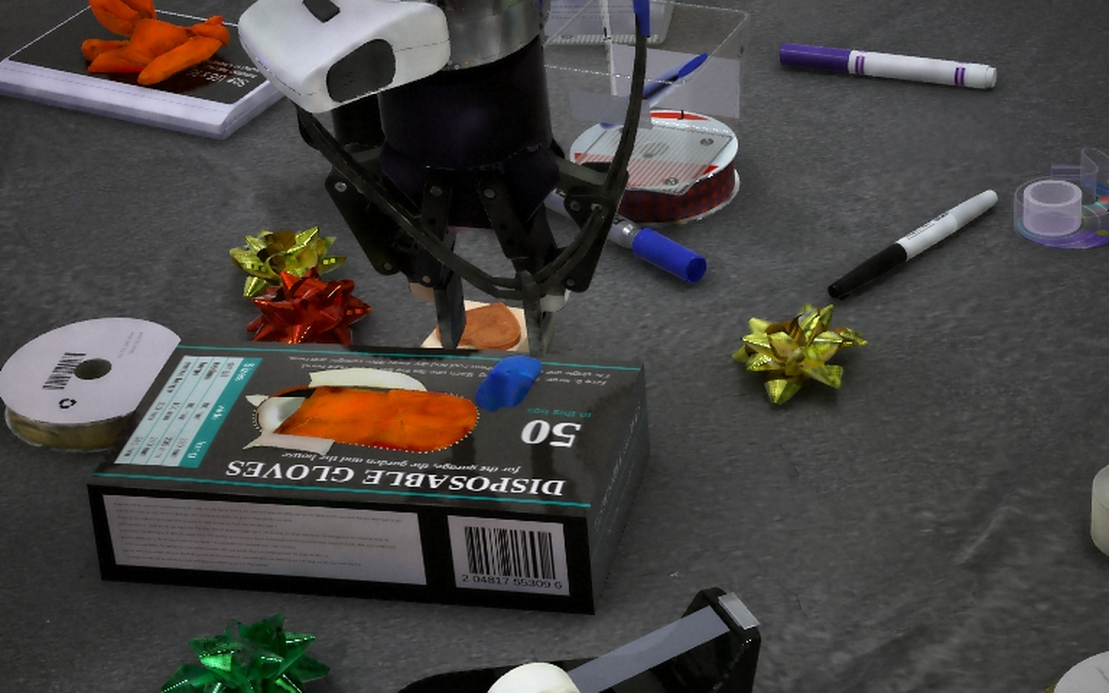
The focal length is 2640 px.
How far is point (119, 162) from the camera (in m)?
1.642
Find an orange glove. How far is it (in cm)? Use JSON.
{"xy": [152, 58], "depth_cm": 171.6}
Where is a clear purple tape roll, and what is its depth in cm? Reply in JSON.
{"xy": [1069, 205], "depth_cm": 145.9}
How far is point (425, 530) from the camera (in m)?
1.202
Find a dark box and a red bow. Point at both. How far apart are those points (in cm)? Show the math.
Dark box: pixel (280, 497), depth ~ 121.0 cm
Red bow: pixel (329, 321), depth ~ 141.0 cm
Offset in the image plane ~ 8.3 cm
Depth offset = 141.0 - 121.0 = 20.0 cm
Total distance = sqrt(offset in the image plane**2 + depth offset**2) = sqrt(8.3**2 + 20.0**2) = 21.7 cm
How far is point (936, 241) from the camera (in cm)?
146.8
